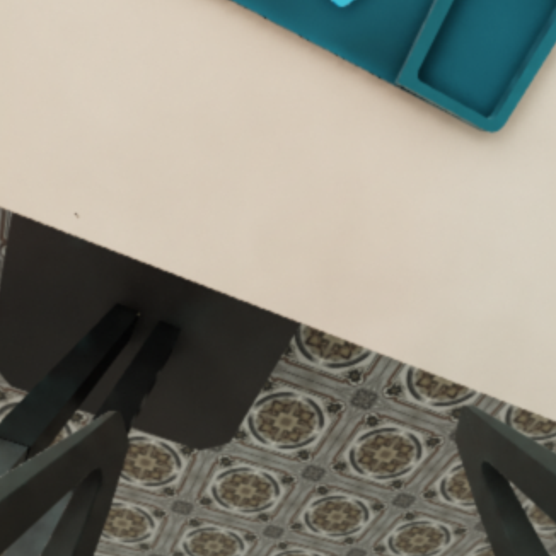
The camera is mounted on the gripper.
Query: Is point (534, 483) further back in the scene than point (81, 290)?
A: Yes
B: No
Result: B
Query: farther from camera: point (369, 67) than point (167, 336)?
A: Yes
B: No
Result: B
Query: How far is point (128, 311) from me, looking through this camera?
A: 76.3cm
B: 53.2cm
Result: A
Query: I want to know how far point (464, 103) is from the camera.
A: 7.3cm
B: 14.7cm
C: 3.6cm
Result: B
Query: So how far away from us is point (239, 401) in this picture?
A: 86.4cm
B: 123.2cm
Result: A
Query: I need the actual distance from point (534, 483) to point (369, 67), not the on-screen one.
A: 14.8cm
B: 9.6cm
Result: A
